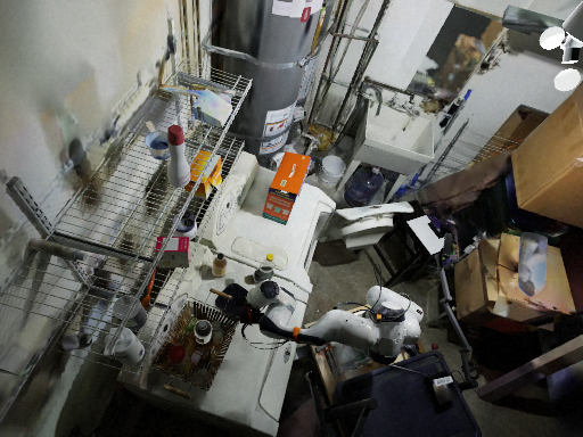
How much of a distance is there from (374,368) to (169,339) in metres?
1.005

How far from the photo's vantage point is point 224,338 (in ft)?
5.000

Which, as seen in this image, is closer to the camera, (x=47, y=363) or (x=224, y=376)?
(x=47, y=363)

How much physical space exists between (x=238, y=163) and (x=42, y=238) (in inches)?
48.32

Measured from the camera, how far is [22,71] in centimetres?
71.3

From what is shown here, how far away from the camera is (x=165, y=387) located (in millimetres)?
1269

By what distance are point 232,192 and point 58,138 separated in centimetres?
102.2

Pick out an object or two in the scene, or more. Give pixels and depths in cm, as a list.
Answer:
- white appliance (273, 397): 149.4 cm
- translucent bag (538, 261): 217.6 cm
- brown wicker basket (186, 321): 152.7 cm
- white bottle (179, 167): 104.5 cm

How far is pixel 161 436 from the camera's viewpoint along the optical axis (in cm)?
202.3

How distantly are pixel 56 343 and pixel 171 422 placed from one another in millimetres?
1217

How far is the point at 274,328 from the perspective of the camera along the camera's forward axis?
1196 mm

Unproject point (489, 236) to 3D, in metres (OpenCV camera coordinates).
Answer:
(1.468, 0.131, 2.486)

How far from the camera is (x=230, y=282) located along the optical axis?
1692 millimetres

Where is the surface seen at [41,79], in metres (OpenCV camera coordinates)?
(-0.575, -0.321, 0.770)

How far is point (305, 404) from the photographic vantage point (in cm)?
228.3

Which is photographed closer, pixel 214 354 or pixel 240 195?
pixel 214 354

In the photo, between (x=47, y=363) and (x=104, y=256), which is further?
(x=104, y=256)

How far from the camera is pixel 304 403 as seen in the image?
2.285m
